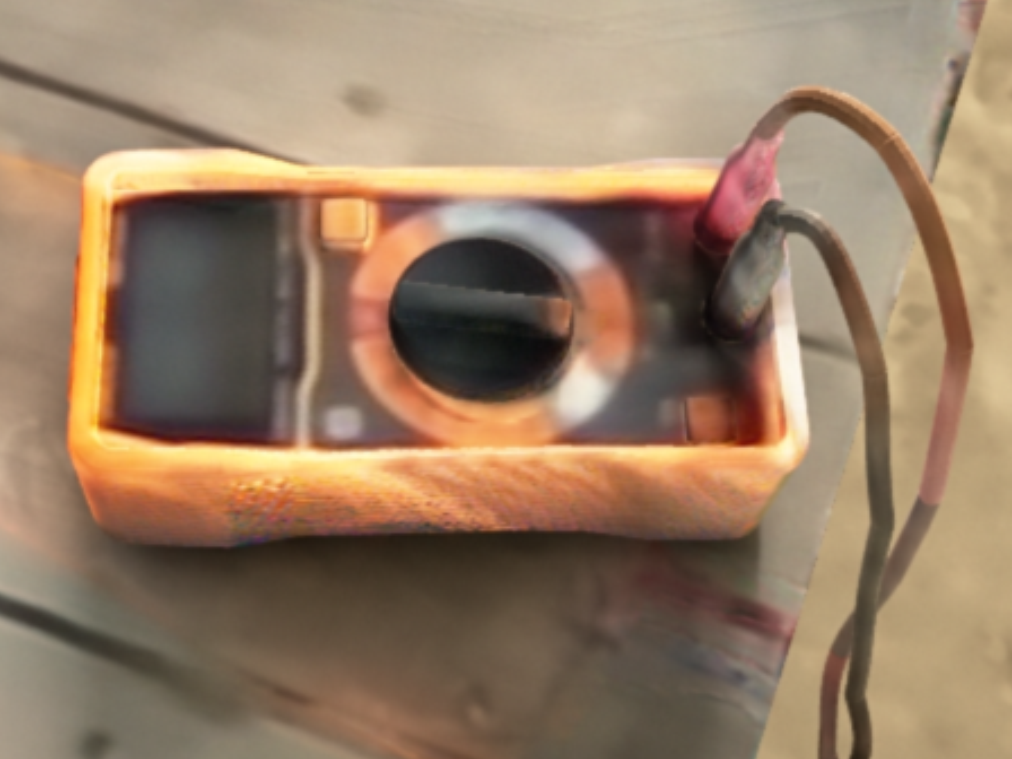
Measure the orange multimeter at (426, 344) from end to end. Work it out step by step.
Actual span ≈ 13.0 cm
Edges: (70, 356), (796, 333)
Span in pixels = sqrt((796 - 70)^2 + (356 - 333)^2) = 726 px
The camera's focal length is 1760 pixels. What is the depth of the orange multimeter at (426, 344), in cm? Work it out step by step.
Depth = focal length * actual span / span in pixels = 1760 * 13.0 / 726 = 31.5 cm
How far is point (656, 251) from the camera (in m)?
0.327
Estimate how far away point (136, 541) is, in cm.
33.6
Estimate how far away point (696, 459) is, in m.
0.307
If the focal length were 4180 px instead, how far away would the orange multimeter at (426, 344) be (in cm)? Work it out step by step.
Depth = focal length * actual span / span in pixels = 4180 * 13.0 / 726 = 74.8 cm
